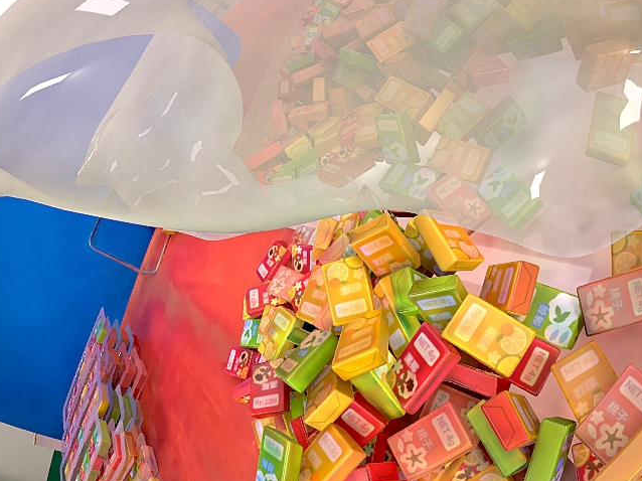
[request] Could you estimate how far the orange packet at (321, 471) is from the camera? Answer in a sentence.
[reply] It's 11.2 centimeters away.
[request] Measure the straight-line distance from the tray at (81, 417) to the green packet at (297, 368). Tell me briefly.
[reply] Looks like 28.1 centimeters.
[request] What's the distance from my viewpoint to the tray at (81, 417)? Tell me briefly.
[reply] Depth: 29.3 centimeters.
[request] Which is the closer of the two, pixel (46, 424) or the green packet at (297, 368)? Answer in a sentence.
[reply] The green packet at (297, 368) sits closer.
